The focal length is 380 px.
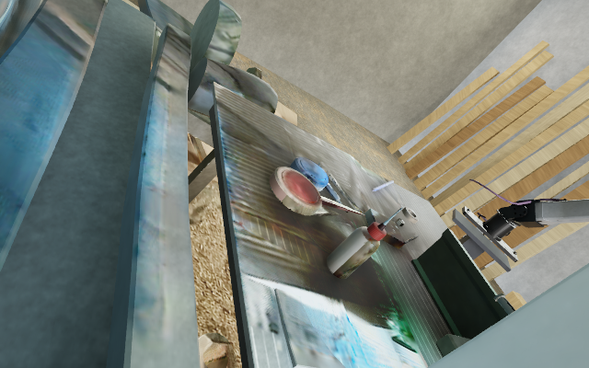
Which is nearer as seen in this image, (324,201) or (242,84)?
(324,201)

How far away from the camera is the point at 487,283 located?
1.970 ft

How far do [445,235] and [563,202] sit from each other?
521 millimetres

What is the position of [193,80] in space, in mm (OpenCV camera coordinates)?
(-225, -231, 854)

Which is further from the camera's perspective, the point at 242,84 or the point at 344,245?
the point at 242,84

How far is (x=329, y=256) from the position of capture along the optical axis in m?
0.543

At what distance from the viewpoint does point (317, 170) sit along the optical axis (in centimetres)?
70.0

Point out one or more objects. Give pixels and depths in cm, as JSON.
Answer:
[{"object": "white bottle", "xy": [361, 243], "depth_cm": 50.1}]

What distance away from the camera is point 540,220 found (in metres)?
1.013

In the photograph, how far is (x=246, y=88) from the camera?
89.1 cm

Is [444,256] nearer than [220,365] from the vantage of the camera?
Yes

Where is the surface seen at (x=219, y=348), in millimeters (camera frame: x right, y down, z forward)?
(-232, 508, 1182)

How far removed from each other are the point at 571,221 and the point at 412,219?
1.444 feet

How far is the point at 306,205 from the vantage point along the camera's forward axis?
0.585 m

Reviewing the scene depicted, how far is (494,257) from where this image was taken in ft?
3.605

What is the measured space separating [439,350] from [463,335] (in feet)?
0.259

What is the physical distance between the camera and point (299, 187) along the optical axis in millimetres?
608

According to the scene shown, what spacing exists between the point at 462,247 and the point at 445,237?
37 millimetres
